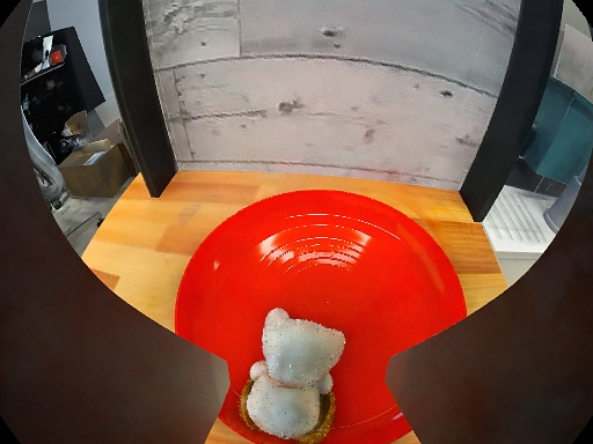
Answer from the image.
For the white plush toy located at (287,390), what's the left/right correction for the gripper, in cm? 0.8 to the left
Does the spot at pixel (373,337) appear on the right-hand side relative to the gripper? Yes.
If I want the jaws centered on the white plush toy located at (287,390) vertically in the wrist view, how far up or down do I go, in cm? 2.0 down
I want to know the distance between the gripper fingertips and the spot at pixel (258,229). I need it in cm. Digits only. 12.9
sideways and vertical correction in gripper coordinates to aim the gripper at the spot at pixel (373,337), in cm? 4.2 to the right; 1.8 down
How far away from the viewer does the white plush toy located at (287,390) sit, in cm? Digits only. 8.9
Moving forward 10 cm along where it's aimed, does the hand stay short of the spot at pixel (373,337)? No.
